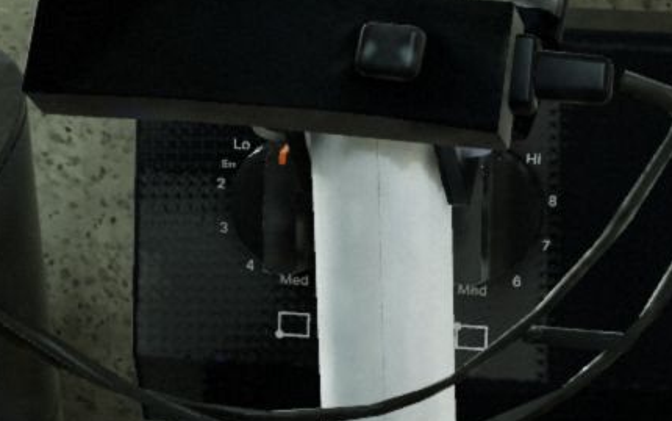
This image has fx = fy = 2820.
Pixel 188,226 is farther from the camera than pixel 114,38 by 39 cm.
Depth comparison of pixel 449,108 and pixel 646,334: the farther is pixel 646,334.
Between pixel 441,121 and pixel 508,157, the one closer to the camera is pixel 441,121.
In this image, the depth of pixel 172,77 is roughly 76 cm.
